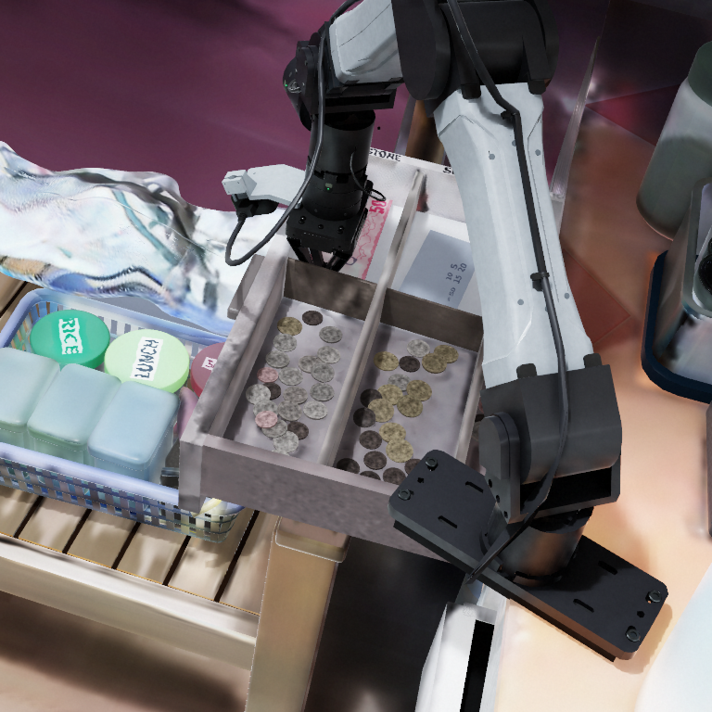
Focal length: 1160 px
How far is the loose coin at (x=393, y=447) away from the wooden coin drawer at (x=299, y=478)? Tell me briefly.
roughly 12.7 centimeters
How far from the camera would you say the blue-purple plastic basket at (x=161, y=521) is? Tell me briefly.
133.1 centimeters, roughly.
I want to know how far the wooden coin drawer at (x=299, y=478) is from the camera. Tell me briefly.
Roughly 96.5 centimeters.
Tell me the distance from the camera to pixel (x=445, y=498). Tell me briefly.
84.7 centimeters from the camera.
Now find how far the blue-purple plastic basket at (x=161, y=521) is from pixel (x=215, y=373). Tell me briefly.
Somewhere around 36.6 centimeters.
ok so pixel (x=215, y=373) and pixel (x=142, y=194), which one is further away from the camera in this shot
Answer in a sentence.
My answer is pixel (x=142, y=194).
